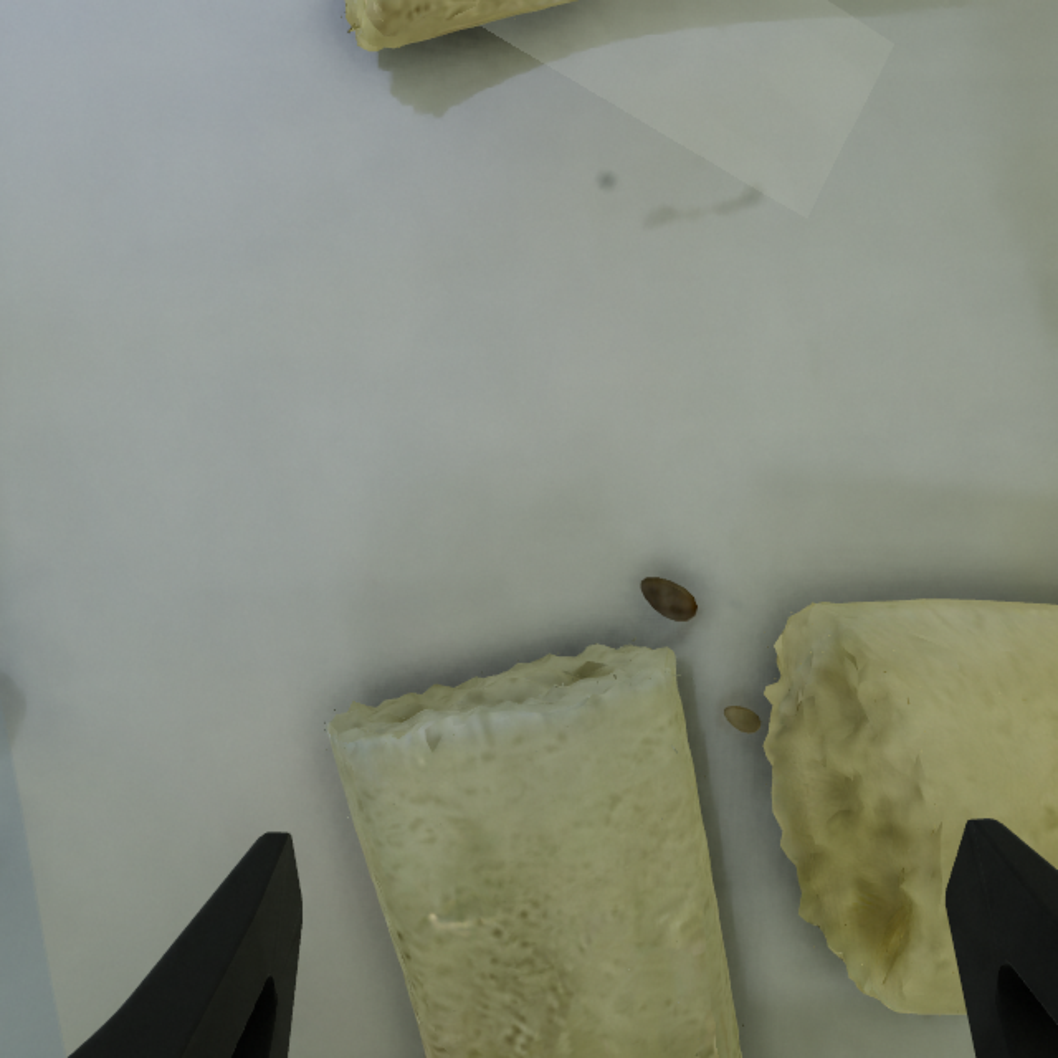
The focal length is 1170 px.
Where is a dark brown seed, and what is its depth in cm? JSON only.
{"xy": [675, 604], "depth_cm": 23.3}
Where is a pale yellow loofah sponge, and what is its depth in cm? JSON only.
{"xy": [498, 837], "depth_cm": 19.8}
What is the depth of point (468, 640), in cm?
23.9
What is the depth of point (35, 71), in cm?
22.6
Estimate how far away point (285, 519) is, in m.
0.24
